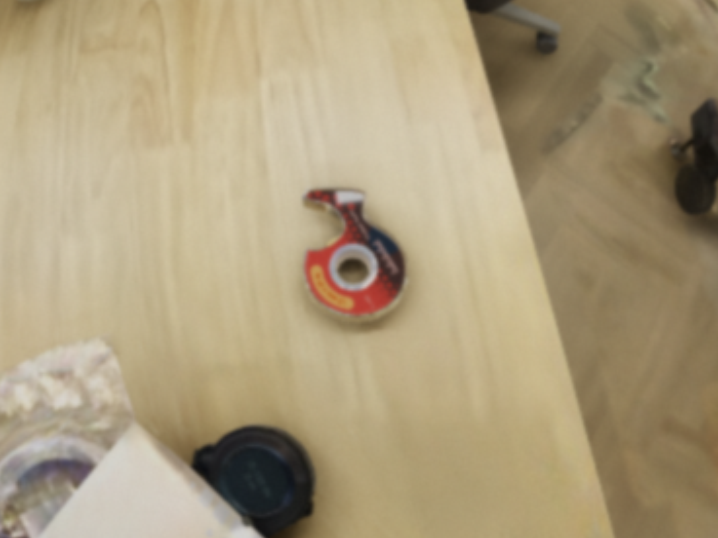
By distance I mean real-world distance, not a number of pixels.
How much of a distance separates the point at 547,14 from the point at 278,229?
47.95 inches

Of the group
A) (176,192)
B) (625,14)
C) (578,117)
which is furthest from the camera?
(625,14)

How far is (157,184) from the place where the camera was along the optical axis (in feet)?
1.214

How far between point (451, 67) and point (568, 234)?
0.792m

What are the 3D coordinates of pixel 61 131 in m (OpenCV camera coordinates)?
(-0.230, -0.094, 0.378)

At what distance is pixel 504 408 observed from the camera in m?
0.338

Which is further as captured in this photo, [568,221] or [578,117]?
[578,117]

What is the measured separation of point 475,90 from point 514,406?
0.232 metres

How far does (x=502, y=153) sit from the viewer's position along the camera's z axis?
387 mm

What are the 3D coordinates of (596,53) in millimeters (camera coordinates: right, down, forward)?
(582, -547, 1245)

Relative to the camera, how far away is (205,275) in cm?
35.5

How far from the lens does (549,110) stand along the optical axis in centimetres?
118.7

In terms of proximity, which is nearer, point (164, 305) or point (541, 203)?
point (164, 305)

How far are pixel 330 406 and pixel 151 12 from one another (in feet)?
1.096

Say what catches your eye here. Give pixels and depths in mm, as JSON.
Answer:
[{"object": "tape dispenser", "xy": [359, 244], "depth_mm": 348}]

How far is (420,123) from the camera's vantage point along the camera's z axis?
391mm

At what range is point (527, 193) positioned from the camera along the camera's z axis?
3.691 feet

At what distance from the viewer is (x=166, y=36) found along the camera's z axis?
40.4 centimetres
